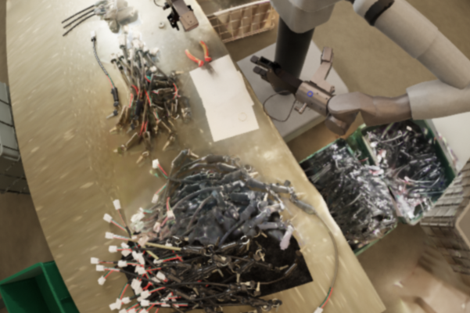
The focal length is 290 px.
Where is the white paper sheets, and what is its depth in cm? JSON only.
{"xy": [230, 101], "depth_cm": 92.4}
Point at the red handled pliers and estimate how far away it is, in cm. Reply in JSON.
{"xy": [206, 48], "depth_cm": 95.0}
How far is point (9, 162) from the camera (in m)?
1.118
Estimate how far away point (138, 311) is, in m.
0.751
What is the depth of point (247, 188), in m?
0.866
